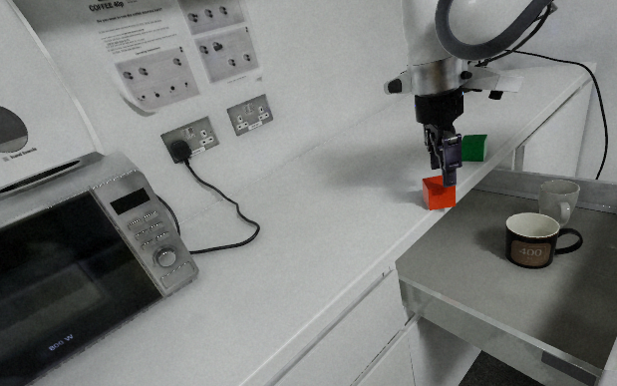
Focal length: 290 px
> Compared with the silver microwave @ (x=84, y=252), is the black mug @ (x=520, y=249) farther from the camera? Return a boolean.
True
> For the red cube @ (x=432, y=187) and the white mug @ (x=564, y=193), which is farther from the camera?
The white mug
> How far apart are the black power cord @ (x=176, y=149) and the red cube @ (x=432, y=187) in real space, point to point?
~64.1 centimeters
